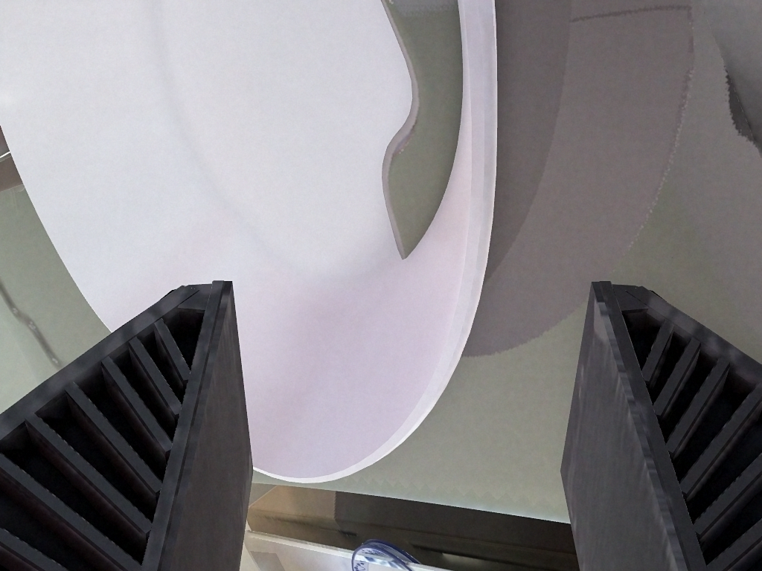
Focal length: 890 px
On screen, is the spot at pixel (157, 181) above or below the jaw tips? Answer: above
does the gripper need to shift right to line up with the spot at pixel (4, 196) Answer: no
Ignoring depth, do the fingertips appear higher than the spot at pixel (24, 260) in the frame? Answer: no
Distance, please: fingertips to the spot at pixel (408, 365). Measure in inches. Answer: 2.7 inches
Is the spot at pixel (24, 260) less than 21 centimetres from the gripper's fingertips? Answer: no
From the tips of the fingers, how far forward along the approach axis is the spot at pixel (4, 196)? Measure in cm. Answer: 24.8 centimetres
